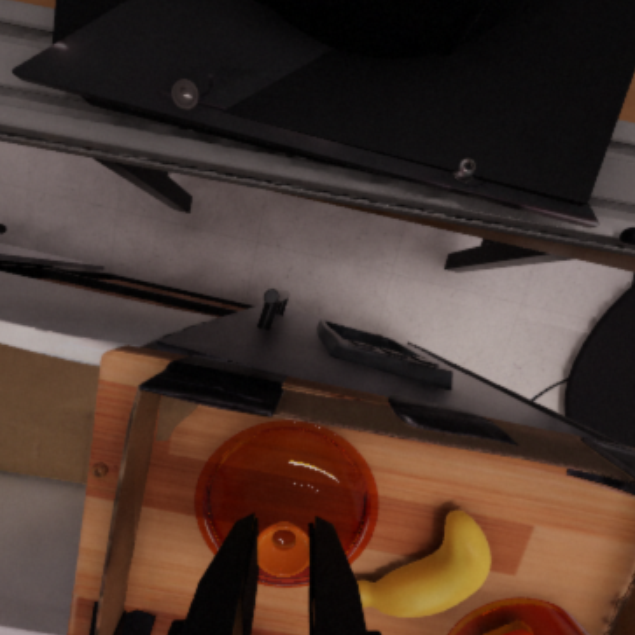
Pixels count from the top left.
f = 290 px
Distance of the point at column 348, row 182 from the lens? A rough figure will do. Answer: Maybe 0.11 m.
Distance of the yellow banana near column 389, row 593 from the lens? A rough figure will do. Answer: Maybe 0.13 m.
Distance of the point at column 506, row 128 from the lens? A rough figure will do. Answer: Maybe 0.10 m.
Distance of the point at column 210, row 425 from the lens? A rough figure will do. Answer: Maybe 0.13 m.
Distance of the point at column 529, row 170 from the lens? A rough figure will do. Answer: Maybe 0.10 m.
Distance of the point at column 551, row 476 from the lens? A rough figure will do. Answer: Maybe 0.14 m.
